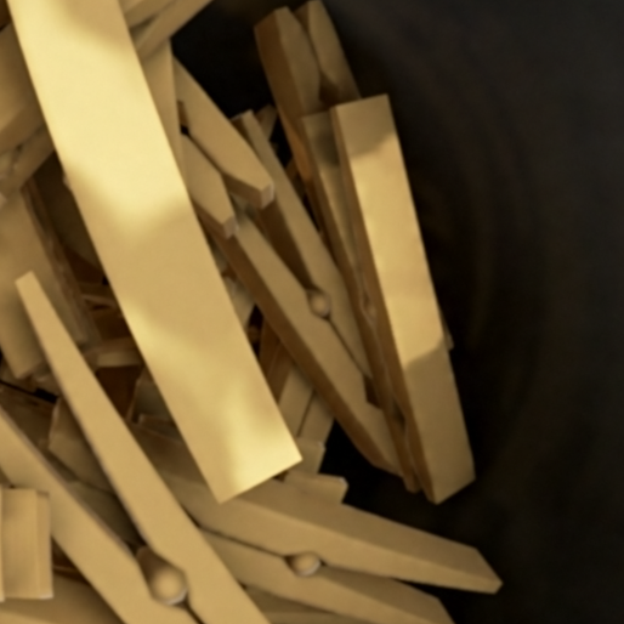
<question>How far does the camera sit from point (x=154, y=21) in centimeters?</question>
<answer>approx. 8.2 centimetres</answer>
<question>quick check: point (x=192, y=395) or point (x=328, y=126) closer to cam?</question>
<answer>point (x=192, y=395)</answer>
<question>Which would the camera see as farther away: point (x=240, y=571) or point (x=115, y=247)?</question>
<answer>point (x=240, y=571)</answer>
<question>Point (x=470, y=480) to point (x=240, y=571), how far in centimeters?</question>
<answer>approx. 5.9 centimetres</answer>
